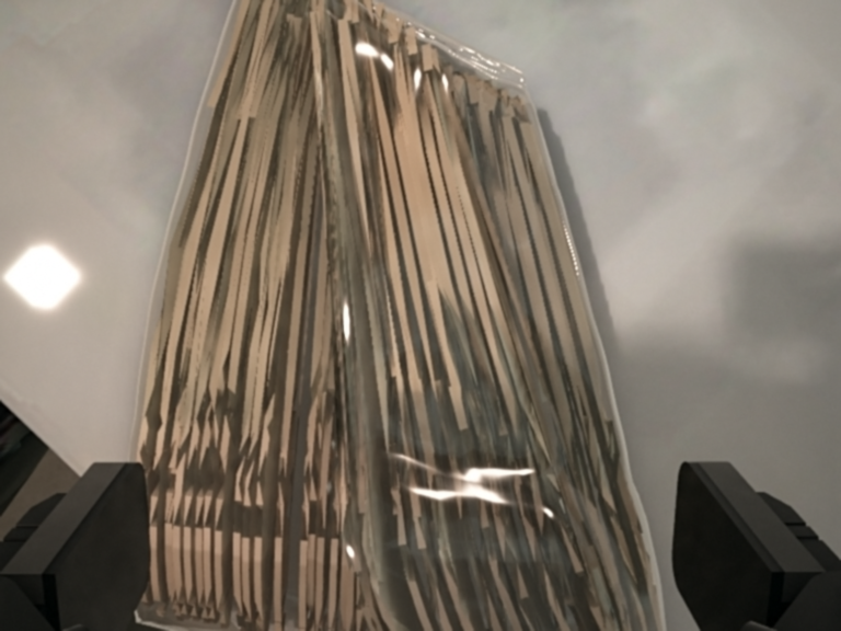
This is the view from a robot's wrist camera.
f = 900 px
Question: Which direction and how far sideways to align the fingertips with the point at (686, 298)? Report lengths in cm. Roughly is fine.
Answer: 9 to the right

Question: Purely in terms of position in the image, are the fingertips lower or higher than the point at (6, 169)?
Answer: lower

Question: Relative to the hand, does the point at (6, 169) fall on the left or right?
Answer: left

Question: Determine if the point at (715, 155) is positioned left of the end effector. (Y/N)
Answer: N

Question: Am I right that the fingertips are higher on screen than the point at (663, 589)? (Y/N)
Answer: Y

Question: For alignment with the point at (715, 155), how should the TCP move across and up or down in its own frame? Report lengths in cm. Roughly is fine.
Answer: 10 to the right, then 5 up

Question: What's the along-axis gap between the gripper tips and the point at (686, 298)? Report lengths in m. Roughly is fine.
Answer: 0.14

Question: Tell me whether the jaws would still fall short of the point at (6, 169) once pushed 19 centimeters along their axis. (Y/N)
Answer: N

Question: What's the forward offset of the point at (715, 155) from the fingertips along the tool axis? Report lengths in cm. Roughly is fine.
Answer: 15

